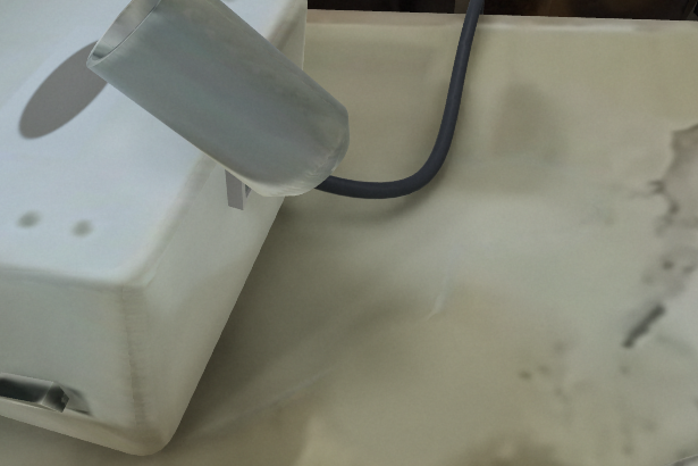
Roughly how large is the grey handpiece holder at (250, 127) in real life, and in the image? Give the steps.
Actual size ≈ 6.4 cm
Opposite edges: (124, 8), (324, 179)
Size in pixels = √((324 - 124)² + (179 - 8)²) = 263 px
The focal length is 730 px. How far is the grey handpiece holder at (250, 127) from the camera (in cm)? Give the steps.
Depth = focal length · actual size / size in pixels = 730 · 6.4 / 263 = 17.8 cm
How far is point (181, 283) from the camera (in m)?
0.187
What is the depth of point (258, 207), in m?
0.244
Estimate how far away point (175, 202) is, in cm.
17.5
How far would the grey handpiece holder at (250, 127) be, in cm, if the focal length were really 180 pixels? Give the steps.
Depth = focal length · actual size / size in pixels = 180 · 6.4 / 263 = 4.4 cm
